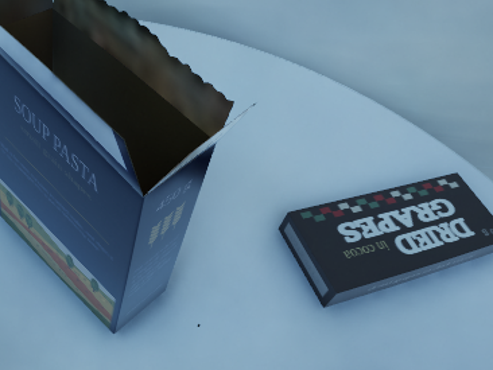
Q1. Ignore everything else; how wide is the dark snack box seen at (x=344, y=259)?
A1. approximately 66 millimetres

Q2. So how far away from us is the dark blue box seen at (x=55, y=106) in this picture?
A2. approximately 207 millimetres

